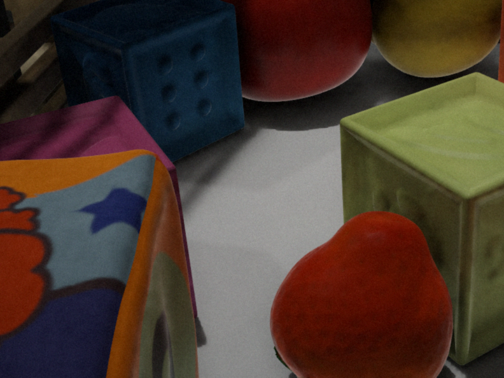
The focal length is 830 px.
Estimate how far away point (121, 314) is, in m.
0.133
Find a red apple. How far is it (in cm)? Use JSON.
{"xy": [321, 23], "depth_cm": 33.6}
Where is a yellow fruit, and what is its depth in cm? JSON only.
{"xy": [443, 7], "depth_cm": 35.0}
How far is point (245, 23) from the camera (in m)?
0.339
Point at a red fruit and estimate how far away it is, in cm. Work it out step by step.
Location: (368, 283)
Opposite edges: (275, 294), (449, 294)
Size in pixels = 449 - 275 = 174 px
True size ≈ 4.2 cm
Distance = focal length · true size / size in pixels = 830 · 4.2 / 174 = 20.0 cm
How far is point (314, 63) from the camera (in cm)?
34.2
